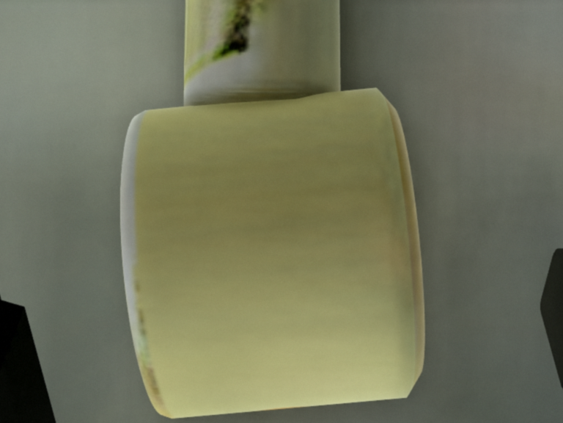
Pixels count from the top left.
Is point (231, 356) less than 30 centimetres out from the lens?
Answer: yes
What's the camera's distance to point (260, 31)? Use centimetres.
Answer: approx. 16.5 centimetres
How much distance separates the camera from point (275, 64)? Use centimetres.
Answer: approx. 16.4 centimetres
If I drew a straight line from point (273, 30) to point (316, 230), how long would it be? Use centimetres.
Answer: approx. 4.3 centimetres
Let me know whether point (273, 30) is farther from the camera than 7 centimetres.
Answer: yes
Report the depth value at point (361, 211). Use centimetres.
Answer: approx. 14.5 centimetres
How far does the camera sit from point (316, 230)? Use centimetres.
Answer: approx. 14.5 centimetres
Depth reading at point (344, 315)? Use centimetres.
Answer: approx. 14.6 centimetres
